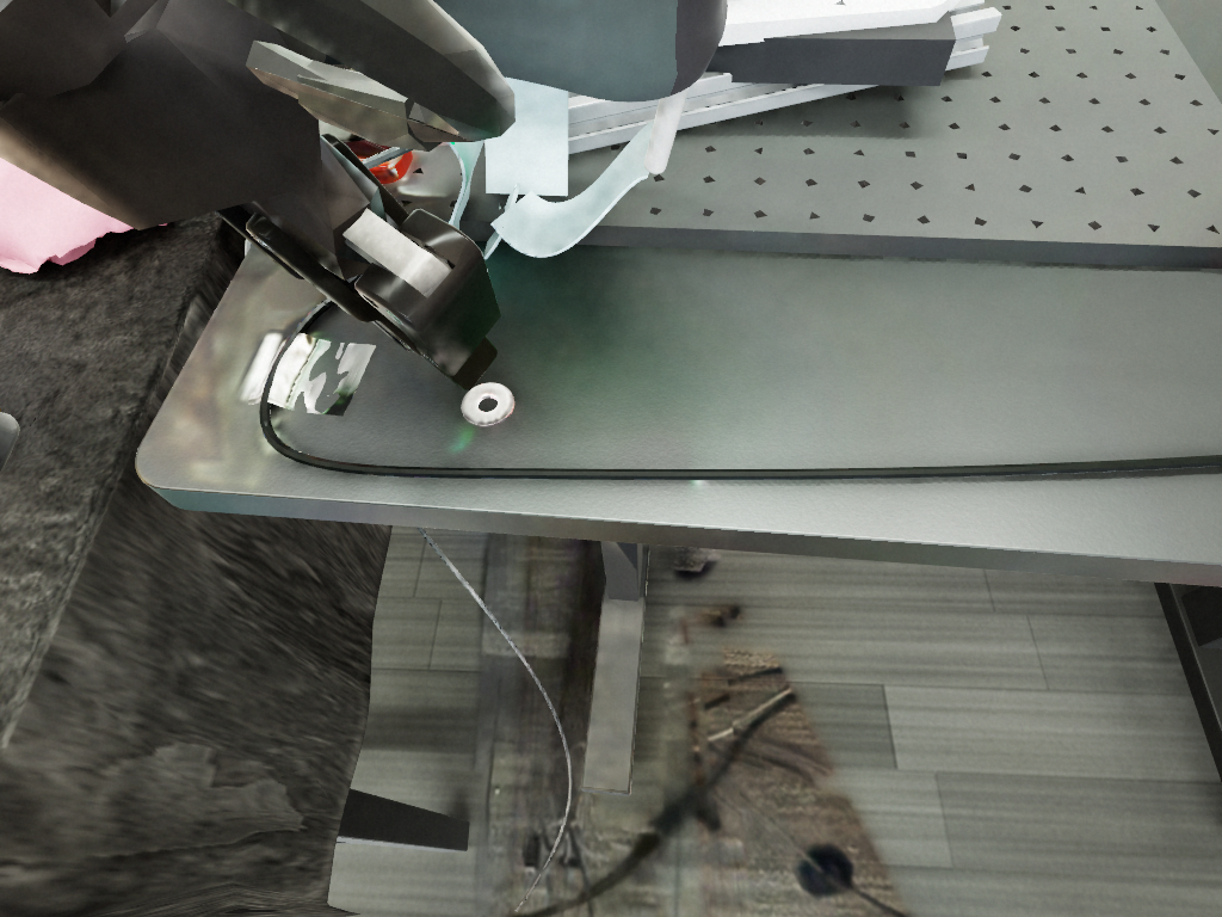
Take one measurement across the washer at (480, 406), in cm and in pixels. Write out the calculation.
Real size ≈ 2.2 cm
Edges: (463, 413), (513, 396)
Apparent size = √((513 - 463)² + (413 - 396)²) = 53 px
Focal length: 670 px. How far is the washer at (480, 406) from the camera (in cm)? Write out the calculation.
Distance from the camera = focal length × real size / apparent size = 670 × 2.2 / 53 = 27.8 cm
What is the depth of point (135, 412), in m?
0.324
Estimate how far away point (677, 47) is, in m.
0.204
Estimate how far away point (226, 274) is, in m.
0.396
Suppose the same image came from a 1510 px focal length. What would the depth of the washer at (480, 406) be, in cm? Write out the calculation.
Distance from the camera = focal length × real size / apparent size = 1510 × 2.2 / 53 = 62.7 cm
